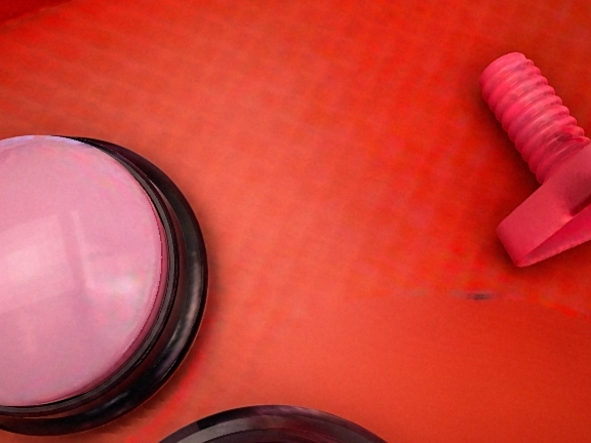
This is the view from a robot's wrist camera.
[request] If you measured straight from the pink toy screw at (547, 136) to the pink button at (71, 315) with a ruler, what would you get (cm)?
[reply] roughly 13.6 centimetres
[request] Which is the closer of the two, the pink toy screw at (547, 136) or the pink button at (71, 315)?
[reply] The pink button, by the look of it.
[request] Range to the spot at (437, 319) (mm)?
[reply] I'd estimate 203 millimetres.
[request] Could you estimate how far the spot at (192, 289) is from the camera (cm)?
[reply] Somewhere near 19.5 centimetres.
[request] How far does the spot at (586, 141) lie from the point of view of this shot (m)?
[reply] It's 0.192 metres away.
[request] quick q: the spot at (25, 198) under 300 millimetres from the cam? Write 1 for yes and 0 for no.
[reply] 1
